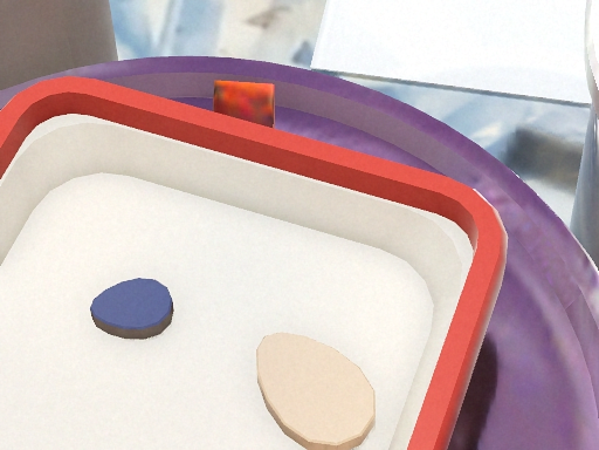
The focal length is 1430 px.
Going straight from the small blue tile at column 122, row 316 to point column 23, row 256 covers 1.0 inches.
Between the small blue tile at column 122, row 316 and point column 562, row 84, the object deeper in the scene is point column 562, row 84.
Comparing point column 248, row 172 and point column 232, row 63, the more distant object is point column 232, row 63.
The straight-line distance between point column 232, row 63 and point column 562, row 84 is 5.2 inches.
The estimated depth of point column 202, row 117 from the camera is 10.6 inches.
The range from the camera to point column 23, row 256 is 10.6 inches.
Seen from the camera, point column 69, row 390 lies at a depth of 10.0 inches.
